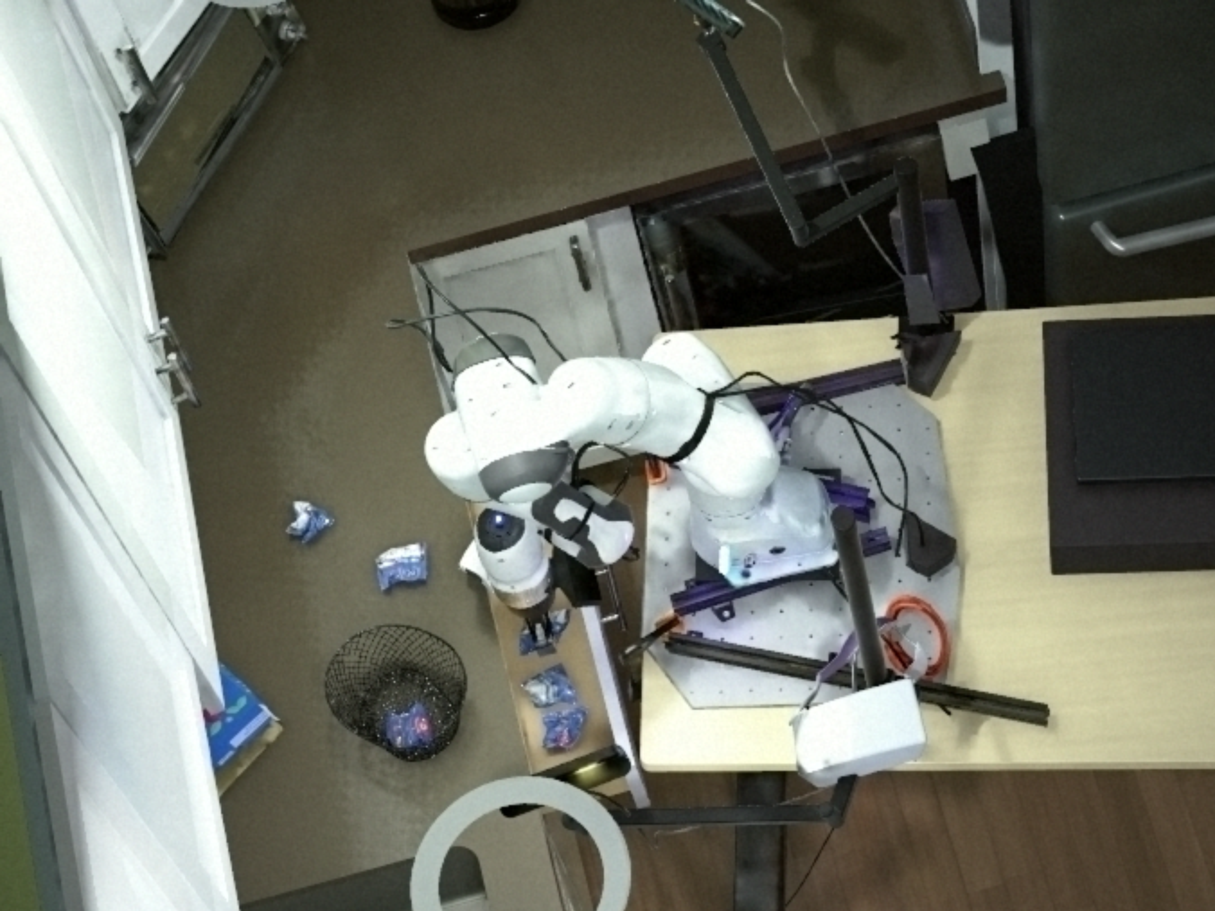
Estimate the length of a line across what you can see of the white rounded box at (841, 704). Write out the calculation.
True span ≈ 16.8 cm
Edge pixels: (789, 720), (912, 684)
Apparent span = √((912 − 789)² + (720 − 684)²) = 128 px
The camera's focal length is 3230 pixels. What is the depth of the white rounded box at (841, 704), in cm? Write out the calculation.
Depth = focal length × true span ÷ apparent span = 3230 × 16.8 ÷ 128 = 423.9 cm
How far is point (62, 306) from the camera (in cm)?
363.1
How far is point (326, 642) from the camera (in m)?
4.52
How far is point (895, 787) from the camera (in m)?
5.33
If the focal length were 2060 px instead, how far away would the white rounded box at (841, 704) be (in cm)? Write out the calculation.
Depth = focal length × true span ÷ apparent span = 2060 × 16.8 ÷ 128 = 270.4 cm
